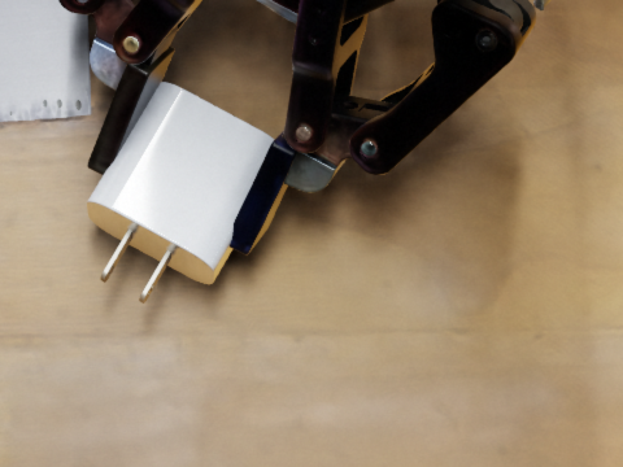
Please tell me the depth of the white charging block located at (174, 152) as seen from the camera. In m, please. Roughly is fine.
Approx. 0.72 meters.
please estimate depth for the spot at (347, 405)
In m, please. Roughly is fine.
Approx. 0.73 meters.
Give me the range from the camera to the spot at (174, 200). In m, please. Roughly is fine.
Approx. 0.71 meters.
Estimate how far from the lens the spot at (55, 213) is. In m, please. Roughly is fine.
Approx. 0.74 meters.
